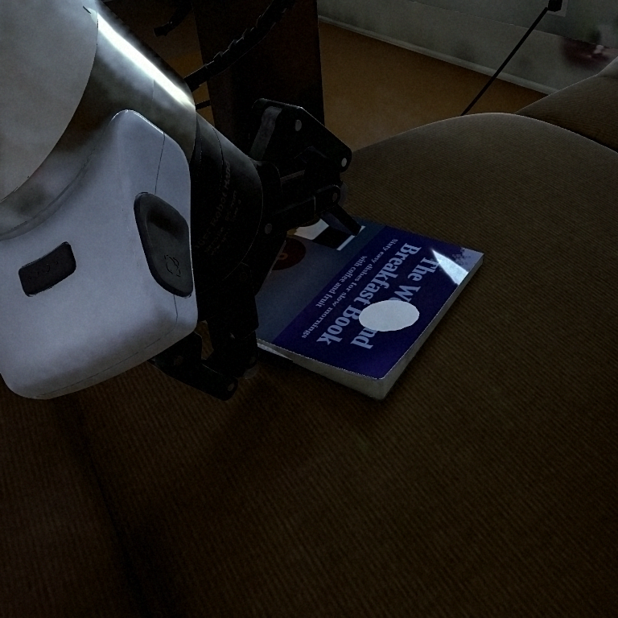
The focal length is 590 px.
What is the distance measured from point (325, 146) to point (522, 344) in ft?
0.582

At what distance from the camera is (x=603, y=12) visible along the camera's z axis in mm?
1604

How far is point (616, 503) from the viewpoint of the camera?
29.3 cm

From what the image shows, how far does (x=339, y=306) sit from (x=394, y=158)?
0.237 meters

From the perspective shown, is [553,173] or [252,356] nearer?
[252,356]

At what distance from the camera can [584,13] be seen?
1.650 m

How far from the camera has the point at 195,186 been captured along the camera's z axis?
0.701 ft

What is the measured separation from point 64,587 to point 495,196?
0.415 meters

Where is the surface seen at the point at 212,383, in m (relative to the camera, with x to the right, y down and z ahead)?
(-0.049, 0.038, 0.301)

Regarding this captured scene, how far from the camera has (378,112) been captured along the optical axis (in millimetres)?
1860

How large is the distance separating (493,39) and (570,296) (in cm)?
182.9

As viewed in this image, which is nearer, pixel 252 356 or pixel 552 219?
pixel 252 356

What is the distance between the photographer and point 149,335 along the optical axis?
167mm

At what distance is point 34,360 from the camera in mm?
178

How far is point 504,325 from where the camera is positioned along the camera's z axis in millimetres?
384

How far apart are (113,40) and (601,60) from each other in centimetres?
183.2

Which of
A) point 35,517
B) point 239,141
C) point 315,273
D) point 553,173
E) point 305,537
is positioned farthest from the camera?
point 239,141

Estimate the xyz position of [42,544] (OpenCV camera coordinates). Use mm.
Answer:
(-136, 120, 301)

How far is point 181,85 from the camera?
0.206 m

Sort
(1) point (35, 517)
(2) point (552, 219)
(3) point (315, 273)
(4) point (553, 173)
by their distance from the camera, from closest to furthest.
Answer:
(1) point (35, 517)
(3) point (315, 273)
(2) point (552, 219)
(4) point (553, 173)

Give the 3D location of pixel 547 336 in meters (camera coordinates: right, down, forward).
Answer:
(0.151, 0.018, 0.374)

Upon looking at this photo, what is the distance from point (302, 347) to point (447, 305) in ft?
0.338

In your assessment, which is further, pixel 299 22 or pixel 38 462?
pixel 299 22
